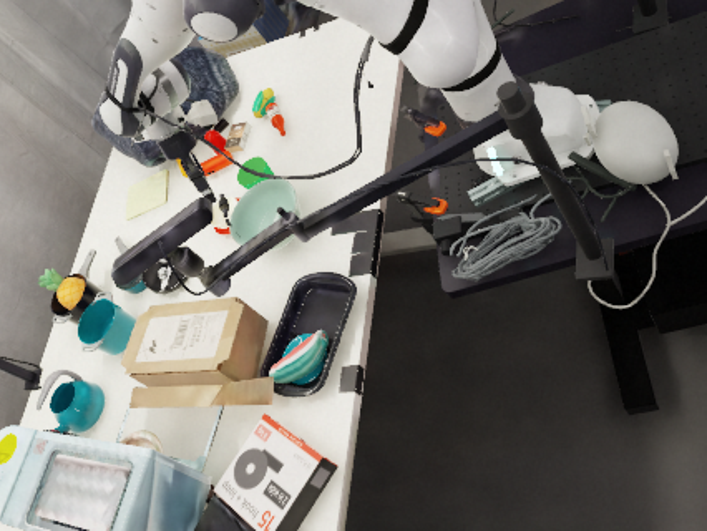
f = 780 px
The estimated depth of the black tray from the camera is 1.53 meters.
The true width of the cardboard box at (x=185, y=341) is 0.29 meters.
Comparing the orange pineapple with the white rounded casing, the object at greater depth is the orange pineapple.
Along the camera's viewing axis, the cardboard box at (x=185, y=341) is 1.52 meters out.
